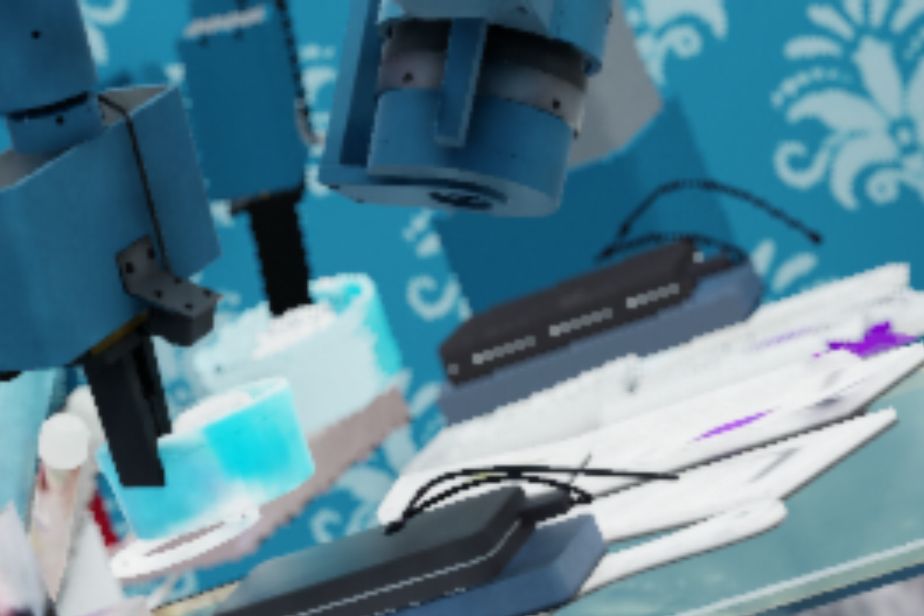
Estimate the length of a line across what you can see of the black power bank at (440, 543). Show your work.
Real size ≈ 4.4 cm
Endpoints: (415, 493), (462, 587)
Apparent size = √((462 - 415)² + (587 - 493)²) = 105 px
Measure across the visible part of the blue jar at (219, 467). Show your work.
Real size ≈ 9.0 cm
Endpoints: (122, 507), (303, 434)
Apparent size = √((303 - 122)² + (507 - 434)²) = 195 px
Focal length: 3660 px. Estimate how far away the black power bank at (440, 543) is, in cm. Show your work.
Distance from the camera = focal length · real size / apparent size = 3660 · 4.4 / 105 = 153.4 cm
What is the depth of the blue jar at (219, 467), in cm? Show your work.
Distance from the camera = focal length · real size / apparent size = 3660 · 9.0 / 195 = 168.9 cm
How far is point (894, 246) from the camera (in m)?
1.649
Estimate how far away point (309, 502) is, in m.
1.788
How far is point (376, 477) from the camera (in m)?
1.772
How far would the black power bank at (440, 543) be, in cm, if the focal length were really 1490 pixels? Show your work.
Distance from the camera = focal length · real size / apparent size = 1490 · 4.4 / 105 = 62.4 cm
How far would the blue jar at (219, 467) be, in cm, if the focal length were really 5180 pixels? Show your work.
Distance from the camera = focal length · real size / apparent size = 5180 · 9.0 / 195 = 239.1 cm
